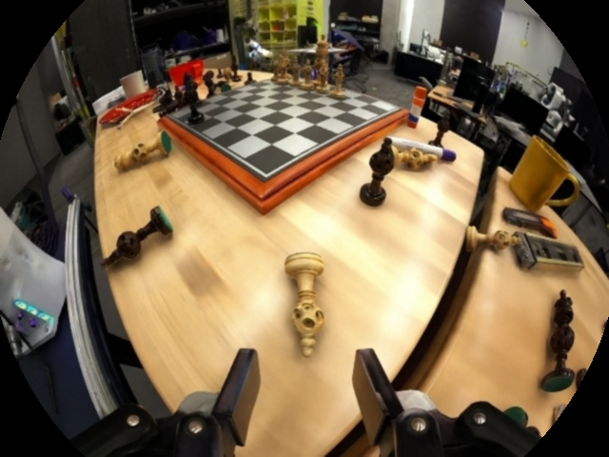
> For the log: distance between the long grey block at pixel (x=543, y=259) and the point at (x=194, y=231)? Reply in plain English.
About 391 millimetres apart.
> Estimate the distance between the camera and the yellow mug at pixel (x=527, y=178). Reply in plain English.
It's roughly 203 millimetres from the lens.
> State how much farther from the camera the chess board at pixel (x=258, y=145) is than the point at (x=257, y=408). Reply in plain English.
My estimate is 141 millimetres.
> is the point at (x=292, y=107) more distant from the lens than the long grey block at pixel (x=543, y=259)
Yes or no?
Yes
